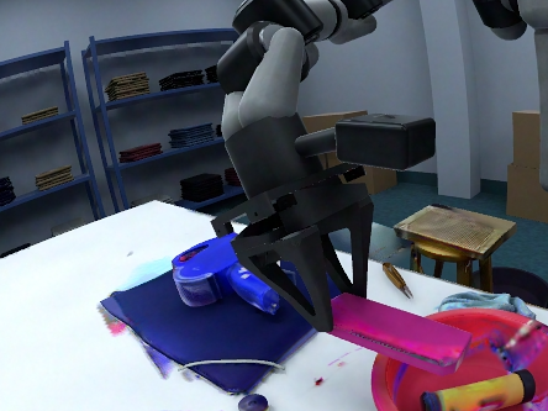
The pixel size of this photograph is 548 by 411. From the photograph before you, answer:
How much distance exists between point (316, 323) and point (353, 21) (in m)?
0.43

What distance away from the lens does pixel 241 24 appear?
0.28 meters

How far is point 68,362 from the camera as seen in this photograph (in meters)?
0.40

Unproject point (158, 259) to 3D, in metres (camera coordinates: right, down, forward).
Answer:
(-0.236, 0.108, 0.713)

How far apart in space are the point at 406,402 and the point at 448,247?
2.638 feet

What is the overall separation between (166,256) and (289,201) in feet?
1.87

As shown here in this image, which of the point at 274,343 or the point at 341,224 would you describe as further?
the point at 274,343

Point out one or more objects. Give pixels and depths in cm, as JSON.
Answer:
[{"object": "pink rectangular block", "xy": [363, 325], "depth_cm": 22.4}, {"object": "small dark disc", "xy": [256, 402], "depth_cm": 29.6}, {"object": "wooden stool", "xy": [444, 254], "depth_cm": 96.4}, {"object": "tan rectangular box", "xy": [441, 230], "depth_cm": 104.6}, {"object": "yellow tube", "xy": [446, 399], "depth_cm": 23.3}]

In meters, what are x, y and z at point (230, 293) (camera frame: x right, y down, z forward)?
(-0.061, 0.120, 0.487)

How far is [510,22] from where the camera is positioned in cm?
49.2

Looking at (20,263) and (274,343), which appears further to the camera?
(20,263)

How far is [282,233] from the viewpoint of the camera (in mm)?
223

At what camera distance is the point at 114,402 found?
0.32 meters

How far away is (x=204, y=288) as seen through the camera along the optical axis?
460mm

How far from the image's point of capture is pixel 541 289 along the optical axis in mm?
1442

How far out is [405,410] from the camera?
26.1 centimetres

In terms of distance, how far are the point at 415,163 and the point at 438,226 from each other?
1.01 meters
